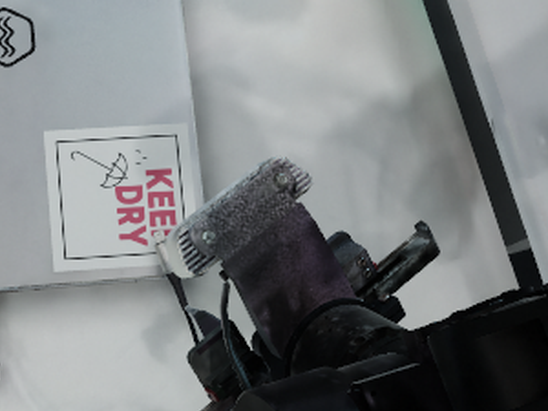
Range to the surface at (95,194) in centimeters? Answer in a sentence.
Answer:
The camera is 94.9 centimetres from the surface at (95,194).
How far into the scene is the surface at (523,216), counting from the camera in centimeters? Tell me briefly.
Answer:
Estimated at 96.1 centimetres.
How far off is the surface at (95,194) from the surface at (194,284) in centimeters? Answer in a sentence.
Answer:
It's about 8.4 centimetres.
